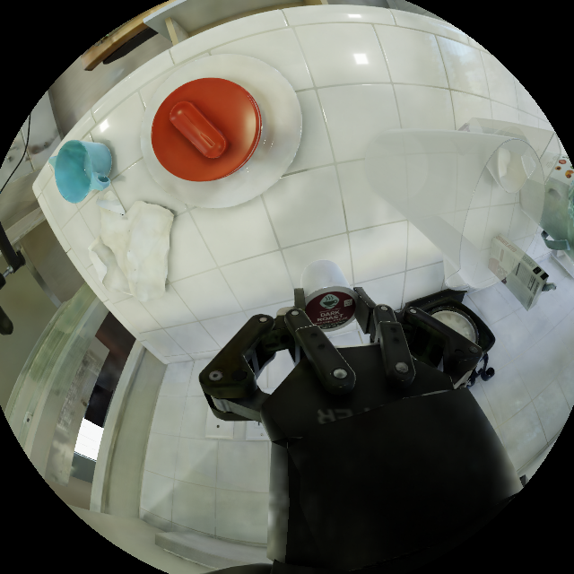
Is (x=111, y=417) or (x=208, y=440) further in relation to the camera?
(x=111, y=417)

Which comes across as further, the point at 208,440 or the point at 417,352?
the point at 208,440

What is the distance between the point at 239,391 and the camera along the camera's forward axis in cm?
7.4

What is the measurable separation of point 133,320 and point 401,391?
0.566 metres

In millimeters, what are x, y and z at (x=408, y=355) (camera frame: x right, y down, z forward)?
(51, 29, 77)

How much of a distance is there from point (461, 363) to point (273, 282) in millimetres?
328

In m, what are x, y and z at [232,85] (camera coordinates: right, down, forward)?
(-0.052, -0.194, 0.136)

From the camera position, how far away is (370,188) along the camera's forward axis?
0.277m

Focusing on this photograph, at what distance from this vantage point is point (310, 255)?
13.70 inches

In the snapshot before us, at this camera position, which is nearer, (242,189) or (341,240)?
(242,189)

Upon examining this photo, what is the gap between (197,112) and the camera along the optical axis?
0.142 m

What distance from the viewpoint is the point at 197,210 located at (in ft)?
0.941

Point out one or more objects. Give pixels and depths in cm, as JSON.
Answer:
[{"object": "crumpled cream sheet", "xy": [133, 257], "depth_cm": 29.5}, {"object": "blue cup", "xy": [89, 175], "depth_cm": 21.0}, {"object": "red lidded container", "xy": [194, 136], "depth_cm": 15.8}, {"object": "translucent plastic pitcher", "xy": [458, 204], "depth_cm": 9.9}]

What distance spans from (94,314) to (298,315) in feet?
5.342

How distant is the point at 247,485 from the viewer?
0.269m

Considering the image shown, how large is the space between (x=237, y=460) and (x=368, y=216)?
0.502m

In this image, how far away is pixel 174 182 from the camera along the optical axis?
237 mm

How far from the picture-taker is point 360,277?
38.2 cm
